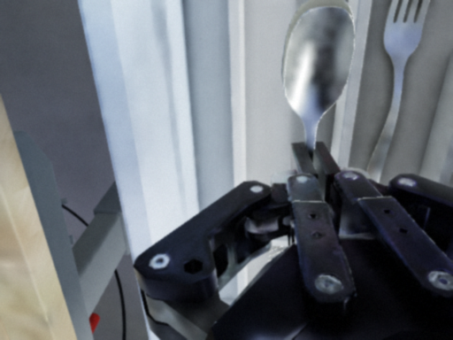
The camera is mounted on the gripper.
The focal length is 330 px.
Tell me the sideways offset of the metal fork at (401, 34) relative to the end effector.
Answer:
76 millimetres to the right.
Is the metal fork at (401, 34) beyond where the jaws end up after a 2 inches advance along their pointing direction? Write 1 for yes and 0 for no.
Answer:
1
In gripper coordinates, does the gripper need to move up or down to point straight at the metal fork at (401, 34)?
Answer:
Up.
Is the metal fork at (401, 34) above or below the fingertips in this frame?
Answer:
Above.
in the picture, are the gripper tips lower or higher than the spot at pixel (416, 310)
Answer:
Higher.
